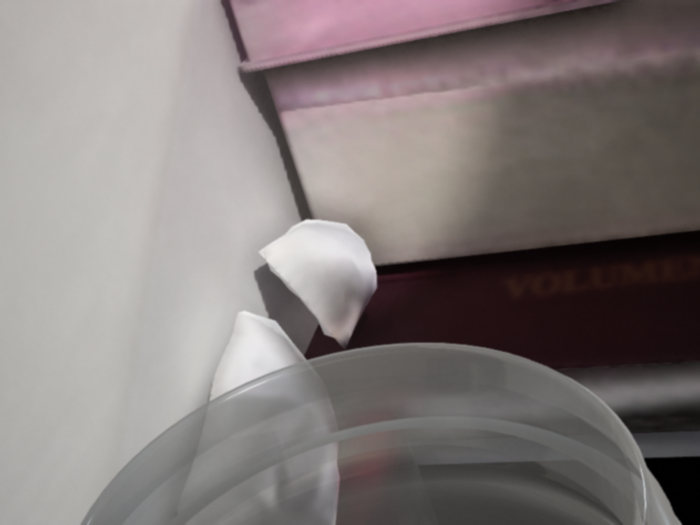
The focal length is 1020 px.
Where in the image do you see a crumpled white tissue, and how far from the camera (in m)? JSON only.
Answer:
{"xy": [325, 258], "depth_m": 0.191}

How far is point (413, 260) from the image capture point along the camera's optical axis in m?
0.22

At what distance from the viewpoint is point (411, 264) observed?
230 mm

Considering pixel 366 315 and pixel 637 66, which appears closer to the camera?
pixel 637 66

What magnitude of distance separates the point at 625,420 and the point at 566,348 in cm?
1.7

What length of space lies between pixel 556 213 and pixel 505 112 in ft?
0.08

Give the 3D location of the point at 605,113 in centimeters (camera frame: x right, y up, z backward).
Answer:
(4.9, 2.9, -19.6)

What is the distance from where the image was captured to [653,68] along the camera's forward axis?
0.19 meters

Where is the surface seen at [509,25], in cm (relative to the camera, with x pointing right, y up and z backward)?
(3.0, 4.5, -19.3)

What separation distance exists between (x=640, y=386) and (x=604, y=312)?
18 mm

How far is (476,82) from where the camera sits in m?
0.20

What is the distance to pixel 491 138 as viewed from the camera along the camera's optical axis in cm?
20.5

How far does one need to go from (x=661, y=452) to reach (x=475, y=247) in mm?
56

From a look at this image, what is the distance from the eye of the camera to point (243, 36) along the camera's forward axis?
205mm

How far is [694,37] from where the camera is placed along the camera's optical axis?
7.27 inches

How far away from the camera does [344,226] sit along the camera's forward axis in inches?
8.31

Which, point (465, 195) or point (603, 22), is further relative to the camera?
point (465, 195)
